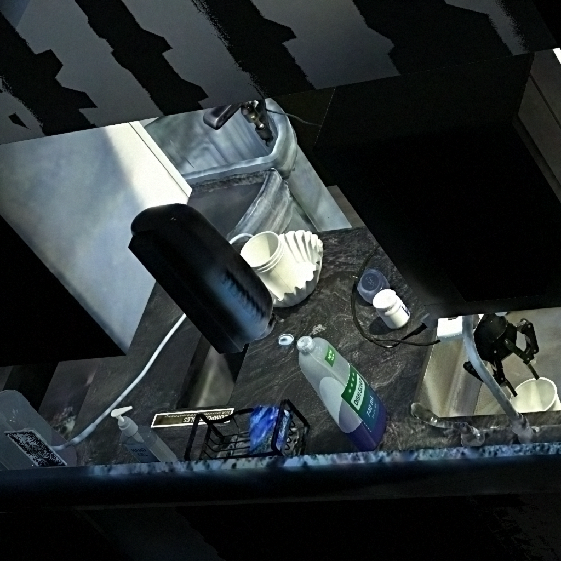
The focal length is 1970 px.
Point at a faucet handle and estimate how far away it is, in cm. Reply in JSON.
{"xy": [421, 413], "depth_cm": 332.6}
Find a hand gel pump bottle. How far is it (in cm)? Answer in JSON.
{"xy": [142, 435], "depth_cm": 361.6}
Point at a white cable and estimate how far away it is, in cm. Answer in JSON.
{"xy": [174, 328], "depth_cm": 388.3}
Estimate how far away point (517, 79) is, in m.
2.592
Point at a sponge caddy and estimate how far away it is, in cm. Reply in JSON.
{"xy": [284, 403], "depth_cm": 350.6}
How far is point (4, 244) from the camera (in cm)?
305.5
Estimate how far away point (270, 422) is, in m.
3.526
